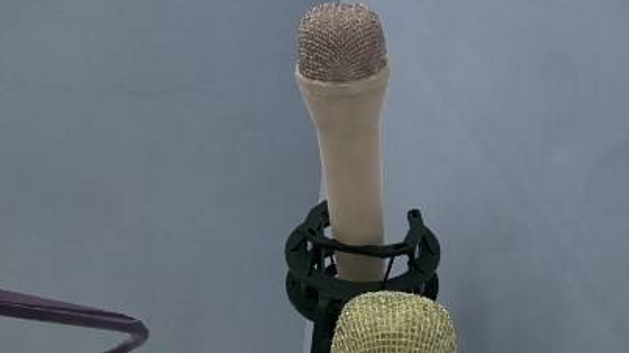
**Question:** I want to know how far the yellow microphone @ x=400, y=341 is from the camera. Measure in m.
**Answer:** 0.225

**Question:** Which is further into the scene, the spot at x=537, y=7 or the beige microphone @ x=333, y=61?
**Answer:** spot at x=537, y=7

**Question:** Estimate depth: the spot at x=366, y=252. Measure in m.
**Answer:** 0.403

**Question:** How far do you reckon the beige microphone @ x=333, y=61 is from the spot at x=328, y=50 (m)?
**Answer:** 0.006

